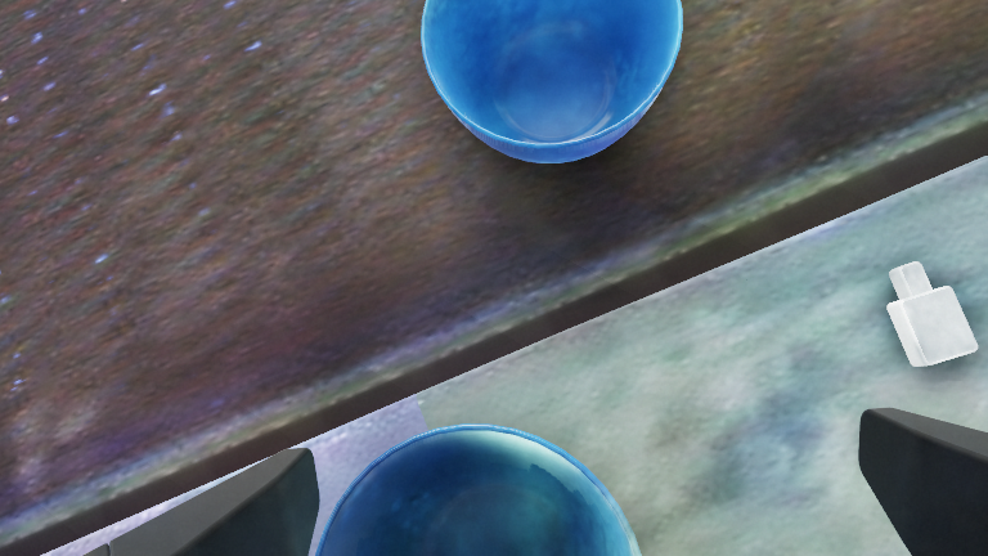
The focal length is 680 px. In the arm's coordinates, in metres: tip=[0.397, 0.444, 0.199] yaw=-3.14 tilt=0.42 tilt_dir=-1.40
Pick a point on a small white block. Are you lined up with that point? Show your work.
Small white block: at (938, 337)
Spot straight below the gripper: (578, 425)
Error right in the image ≈ 0.113 m
Error up in the image ≈ 0.020 m
Image right, in the arm's axes = (cos(yaw), sin(yaw)) = (cos(-3.14), sin(-3.14)) = (-1.000, -0.002)
Image up, in the arm's axes = (-sin(yaw), cos(yaw)) = (0.002, -1.000)
Move = error right × image right + error up × image up = 0.113 × (-1.000, -0.002) + 0.020 × (0.002, -1.000) = (-0.113, -0.020) m
New position = tip + move = (0.397, 0.444) + (-0.113, -0.020) = (0.284, 0.424) m
Length of the move = √((-0.113)² + (-0.020)²) = 0.115 m
Lined up (within 0.02 m)? 0.115 ≥ 0.02, so no
